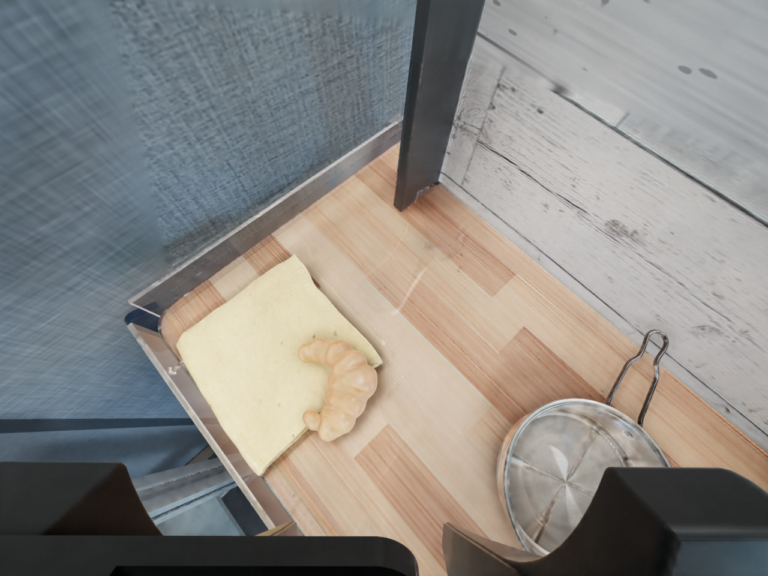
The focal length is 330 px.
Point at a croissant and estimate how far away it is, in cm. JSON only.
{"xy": [352, 394], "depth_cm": 20.1}
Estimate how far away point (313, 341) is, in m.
0.220
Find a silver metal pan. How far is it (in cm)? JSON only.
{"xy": [543, 459], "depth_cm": 21.0}
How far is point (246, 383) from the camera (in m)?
0.218
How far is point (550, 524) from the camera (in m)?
0.197
